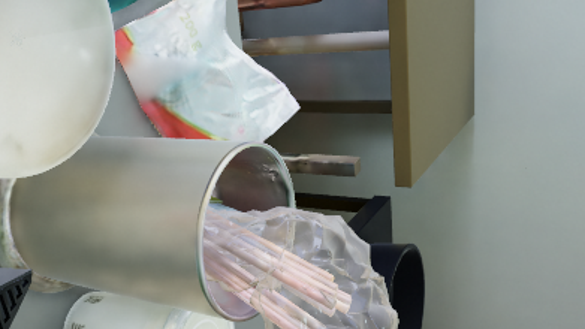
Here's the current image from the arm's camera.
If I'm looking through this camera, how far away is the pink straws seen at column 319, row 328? 28.7 centimetres or so.
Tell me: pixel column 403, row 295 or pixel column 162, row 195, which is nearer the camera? pixel column 162, row 195
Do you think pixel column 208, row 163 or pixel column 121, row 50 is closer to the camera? The closer one is pixel column 208, row 163.
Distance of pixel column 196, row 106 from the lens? Close to 49.1 centimetres.
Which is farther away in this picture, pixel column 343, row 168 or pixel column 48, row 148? That would be pixel column 343, row 168.
